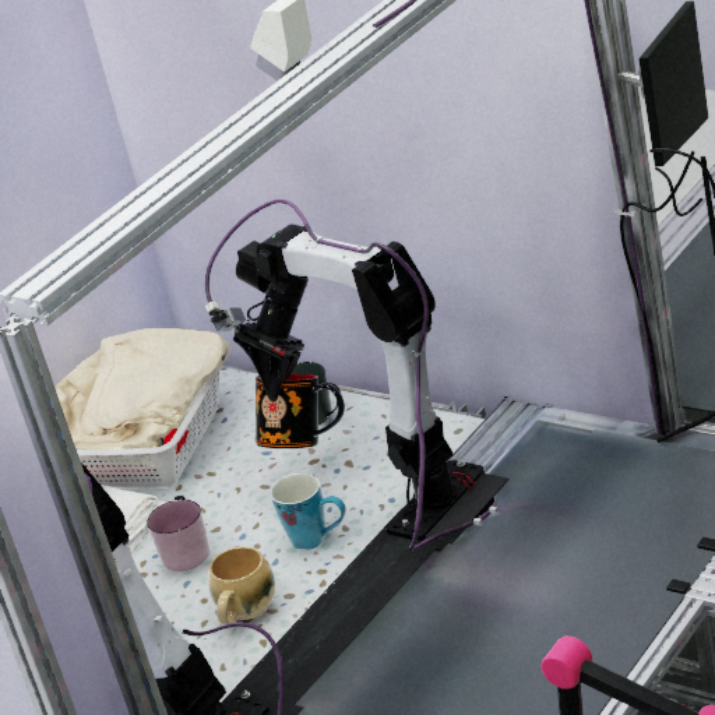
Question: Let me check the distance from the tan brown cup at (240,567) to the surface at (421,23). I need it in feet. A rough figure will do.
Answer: Roughly 3 ft.

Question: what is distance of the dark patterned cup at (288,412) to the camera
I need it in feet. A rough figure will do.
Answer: Around 11 ft.

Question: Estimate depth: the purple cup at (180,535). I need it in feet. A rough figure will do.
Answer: Estimated at 10 ft.

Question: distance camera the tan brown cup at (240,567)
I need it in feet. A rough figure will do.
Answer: Around 10 ft.

